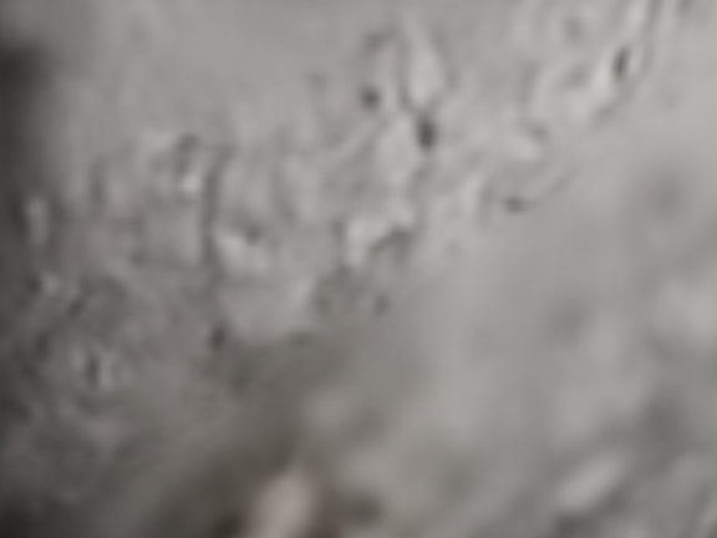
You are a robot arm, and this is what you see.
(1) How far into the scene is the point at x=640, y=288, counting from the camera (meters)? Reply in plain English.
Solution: Seen from the camera, the point at x=640, y=288 lies at a depth of 0.076 m.
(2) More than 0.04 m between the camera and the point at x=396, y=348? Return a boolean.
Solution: true
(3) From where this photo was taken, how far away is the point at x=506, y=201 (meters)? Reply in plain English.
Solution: From where the picture was taken, the point at x=506, y=201 is about 0.072 m away.
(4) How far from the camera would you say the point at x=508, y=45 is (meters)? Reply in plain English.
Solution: Seen from the camera, the point at x=508, y=45 lies at a depth of 0.067 m.
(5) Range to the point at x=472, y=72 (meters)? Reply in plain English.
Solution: The scene depth at the point at x=472, y=72 is 0.068 m.
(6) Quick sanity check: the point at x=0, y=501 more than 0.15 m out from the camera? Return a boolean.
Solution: false
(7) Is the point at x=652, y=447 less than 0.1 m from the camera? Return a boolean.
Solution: true
